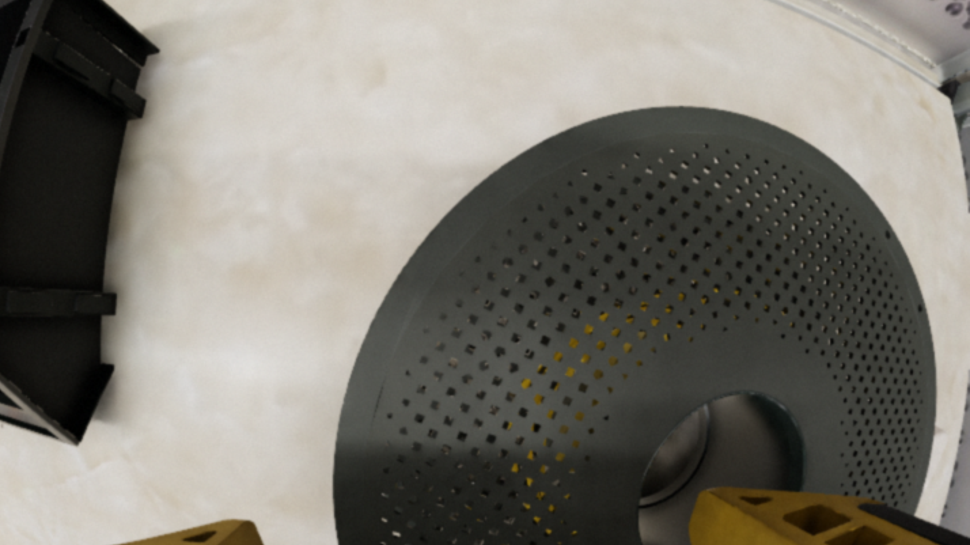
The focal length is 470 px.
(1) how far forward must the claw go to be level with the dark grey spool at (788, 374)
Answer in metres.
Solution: 0.020 metres.
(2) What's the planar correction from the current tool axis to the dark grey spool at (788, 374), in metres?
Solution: 0.081 metres right; 0.024 metres up.
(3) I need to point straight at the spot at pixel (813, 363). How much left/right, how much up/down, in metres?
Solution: 0.090 metres right; 0.027 metres up.
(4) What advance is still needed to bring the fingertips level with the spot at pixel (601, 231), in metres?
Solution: 0.033 metres.
